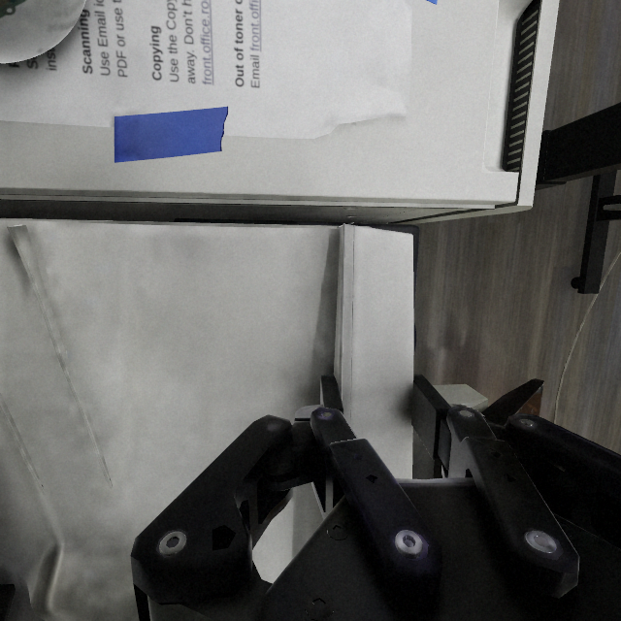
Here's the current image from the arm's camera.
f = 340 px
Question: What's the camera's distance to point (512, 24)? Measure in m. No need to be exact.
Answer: 0.22 m.

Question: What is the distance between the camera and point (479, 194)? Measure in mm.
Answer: 223 mm.

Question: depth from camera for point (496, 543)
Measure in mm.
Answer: 72 mm.

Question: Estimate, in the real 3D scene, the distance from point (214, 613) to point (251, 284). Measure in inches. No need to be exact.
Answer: 4 in.

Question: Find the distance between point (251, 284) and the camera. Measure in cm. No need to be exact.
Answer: 15 cm.

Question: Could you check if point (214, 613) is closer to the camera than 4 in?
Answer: Yes.

